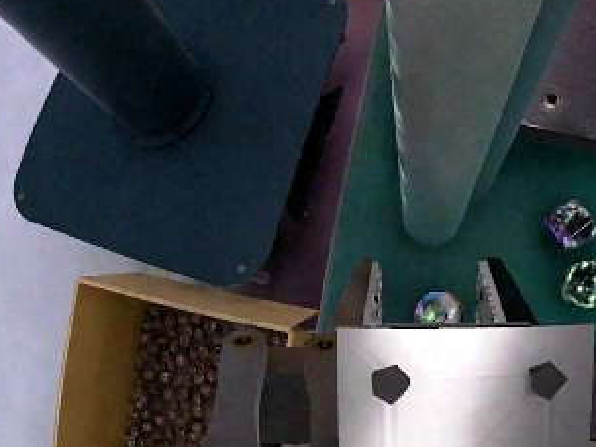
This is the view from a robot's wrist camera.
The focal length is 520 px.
[request] Estimate depth: the tall grey tube located at (451, 18). [m]
[reply] 0.061 meters
[request] If you stretched a string from the tall grey tube located at (451, 18) straight to pixel (593, 436), how long would it be, in m?
[reply] 0.109 meters
[request] Estimate the camera's range to pixel (322, 71). [m]
[reply] 0.787 meters
[request] Could you tell me how far apart pixel (322, 71) and pixel (81, 36) really are, in m?
[reply] 0.382 meters
[request] Which object, pixel (81, 36) or pixel (410, 24), has more distance to the camera?
[reply] pixel (81, 36)
